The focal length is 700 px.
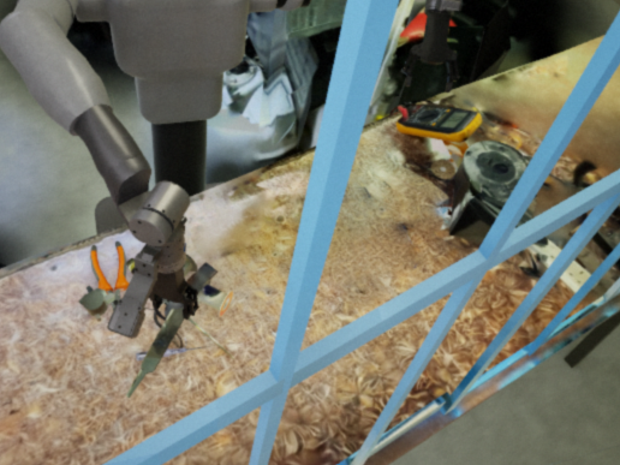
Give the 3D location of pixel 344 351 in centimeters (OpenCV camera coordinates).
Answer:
(2.7, 9.4, 55.9)

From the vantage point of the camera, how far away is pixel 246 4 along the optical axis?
4.379 feet

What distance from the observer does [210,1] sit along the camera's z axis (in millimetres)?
1288

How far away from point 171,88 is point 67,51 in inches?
17.90

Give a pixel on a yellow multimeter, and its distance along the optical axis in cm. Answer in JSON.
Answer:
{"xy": [437, 115], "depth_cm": 157.0}

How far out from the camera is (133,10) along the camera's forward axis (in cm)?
125.9

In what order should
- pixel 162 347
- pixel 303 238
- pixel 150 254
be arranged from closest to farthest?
pixel 303 238
pixel 150 254
pixel 162 347

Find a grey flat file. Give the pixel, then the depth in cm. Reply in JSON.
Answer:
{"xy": [174, 321], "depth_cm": 125.0}

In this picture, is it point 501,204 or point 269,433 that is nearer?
point 269,433

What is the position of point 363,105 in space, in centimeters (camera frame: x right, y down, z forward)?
(2.2, -5.3, 29.3)

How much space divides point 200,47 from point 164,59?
0.074m

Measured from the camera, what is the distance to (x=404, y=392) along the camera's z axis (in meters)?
0.848

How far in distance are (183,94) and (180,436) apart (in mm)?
1104

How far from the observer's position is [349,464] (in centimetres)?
113.0

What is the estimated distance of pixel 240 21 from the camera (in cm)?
134.9

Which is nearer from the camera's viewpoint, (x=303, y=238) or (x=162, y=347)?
(x=303, y=238)

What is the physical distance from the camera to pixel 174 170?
1.713 m

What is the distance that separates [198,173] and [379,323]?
1.268m

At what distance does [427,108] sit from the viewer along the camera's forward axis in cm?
161.3
